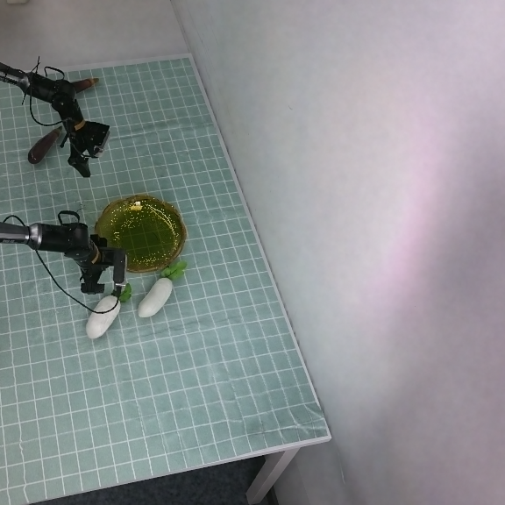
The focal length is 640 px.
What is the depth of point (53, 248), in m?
1.335
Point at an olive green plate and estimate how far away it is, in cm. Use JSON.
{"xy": [140, 216], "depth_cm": 180.3}
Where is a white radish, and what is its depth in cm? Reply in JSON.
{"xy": [146, 303], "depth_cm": 161.3}
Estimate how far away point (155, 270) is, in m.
1.680
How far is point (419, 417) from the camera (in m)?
1.103
